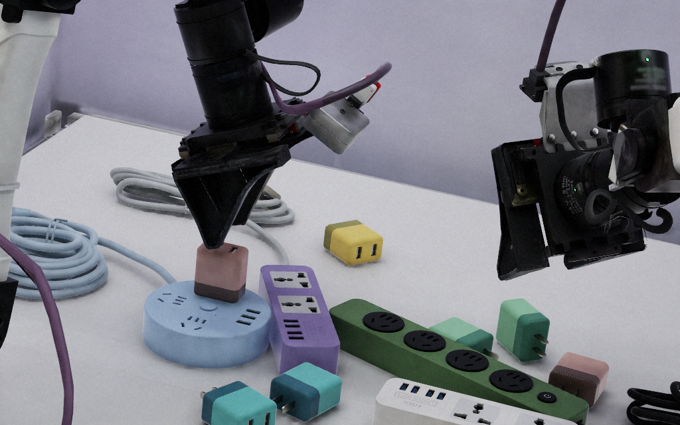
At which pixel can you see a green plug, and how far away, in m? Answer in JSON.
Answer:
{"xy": [512, 331], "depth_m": 1.521}

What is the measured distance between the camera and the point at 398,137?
1916 millimetres

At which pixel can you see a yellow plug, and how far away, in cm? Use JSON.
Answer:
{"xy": [355, 244], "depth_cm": 165.8}

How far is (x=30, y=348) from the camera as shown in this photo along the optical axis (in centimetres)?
144.8

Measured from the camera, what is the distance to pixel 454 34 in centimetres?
185.2

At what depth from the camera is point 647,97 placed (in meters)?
1.257

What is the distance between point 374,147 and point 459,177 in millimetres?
102

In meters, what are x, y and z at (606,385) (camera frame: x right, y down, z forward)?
(0.231, 0.150, 1.497)

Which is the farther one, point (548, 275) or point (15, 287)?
point (548, 275)

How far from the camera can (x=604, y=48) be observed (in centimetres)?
180.4

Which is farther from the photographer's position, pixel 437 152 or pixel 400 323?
pixel 437 152

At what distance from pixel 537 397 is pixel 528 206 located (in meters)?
0.161

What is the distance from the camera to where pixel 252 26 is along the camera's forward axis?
1452 millimetres

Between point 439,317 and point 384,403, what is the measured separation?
0.781ft

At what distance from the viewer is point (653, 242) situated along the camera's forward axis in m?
1.802

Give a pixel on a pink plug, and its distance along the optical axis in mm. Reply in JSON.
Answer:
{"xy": [217, 269], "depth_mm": 1486}

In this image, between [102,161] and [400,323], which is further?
[102,161]

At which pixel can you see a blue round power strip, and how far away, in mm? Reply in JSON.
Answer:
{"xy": [168, 335], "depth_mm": 1445}

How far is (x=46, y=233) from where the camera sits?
5.236 feet

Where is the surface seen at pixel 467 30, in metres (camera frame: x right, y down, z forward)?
(0.136, -0.194, 1.846)

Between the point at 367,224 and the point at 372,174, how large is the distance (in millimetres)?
183
